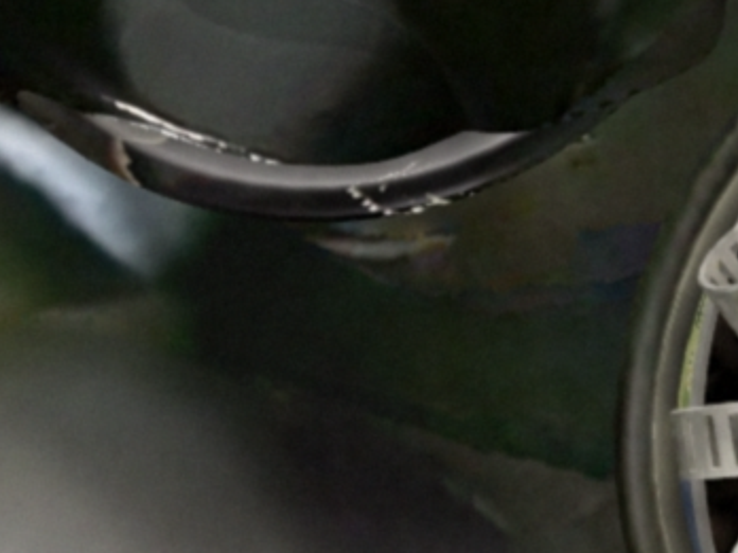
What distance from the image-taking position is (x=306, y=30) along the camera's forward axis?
1.171 feet

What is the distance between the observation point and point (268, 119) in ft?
1.119

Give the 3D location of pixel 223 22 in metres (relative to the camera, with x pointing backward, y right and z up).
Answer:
(-0.352, -0.033, 0.059)

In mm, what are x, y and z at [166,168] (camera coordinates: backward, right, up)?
(-365, -48, 26)

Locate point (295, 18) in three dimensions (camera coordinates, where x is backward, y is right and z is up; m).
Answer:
(-0.359, -0.017, 0.061)

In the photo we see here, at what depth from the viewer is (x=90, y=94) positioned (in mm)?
360

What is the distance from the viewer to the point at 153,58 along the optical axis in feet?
1.123

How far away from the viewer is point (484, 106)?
0.350 meters

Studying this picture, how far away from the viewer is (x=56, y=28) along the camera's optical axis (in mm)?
349

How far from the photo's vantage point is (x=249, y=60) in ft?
1.136

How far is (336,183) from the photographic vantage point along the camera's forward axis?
1.240ft

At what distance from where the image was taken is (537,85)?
0.343 meters
